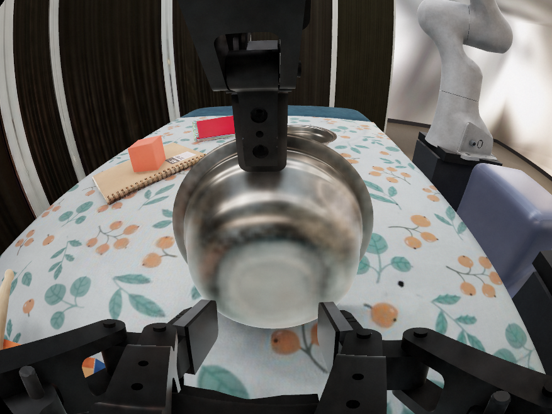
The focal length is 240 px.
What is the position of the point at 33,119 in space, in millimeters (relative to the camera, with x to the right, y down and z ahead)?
(-666, -232, 367)

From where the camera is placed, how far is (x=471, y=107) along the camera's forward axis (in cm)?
38.2

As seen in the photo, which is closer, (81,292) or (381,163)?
(81,292)

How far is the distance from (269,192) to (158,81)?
0.98 m

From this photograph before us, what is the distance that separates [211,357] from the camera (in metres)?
0.14

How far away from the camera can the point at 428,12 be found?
323mm

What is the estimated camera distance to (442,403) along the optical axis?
0.04 metres

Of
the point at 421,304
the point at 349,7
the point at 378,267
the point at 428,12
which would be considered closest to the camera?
the point at 421,304

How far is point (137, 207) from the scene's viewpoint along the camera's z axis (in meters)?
0.30

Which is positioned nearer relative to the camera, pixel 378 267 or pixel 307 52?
pixel 378 267

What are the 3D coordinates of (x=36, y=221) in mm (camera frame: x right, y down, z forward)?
(-426, 29, 264)

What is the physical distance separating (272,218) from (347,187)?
0.05 m

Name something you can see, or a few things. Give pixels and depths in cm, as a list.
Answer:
- orange cube [146,149]: 35.4 cm
- steel bowl [298,243]: 9.7 cm
- brown spiral notebook [123,175]: 36.6 cm
- red spiral notebook [212,125]: 62.2 cm

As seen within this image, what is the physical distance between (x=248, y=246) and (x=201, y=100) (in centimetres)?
111.9

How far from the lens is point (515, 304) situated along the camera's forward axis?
182 millimetres

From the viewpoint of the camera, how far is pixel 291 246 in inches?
3.85

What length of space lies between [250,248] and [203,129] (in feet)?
1.88

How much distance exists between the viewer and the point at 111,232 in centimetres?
25.2
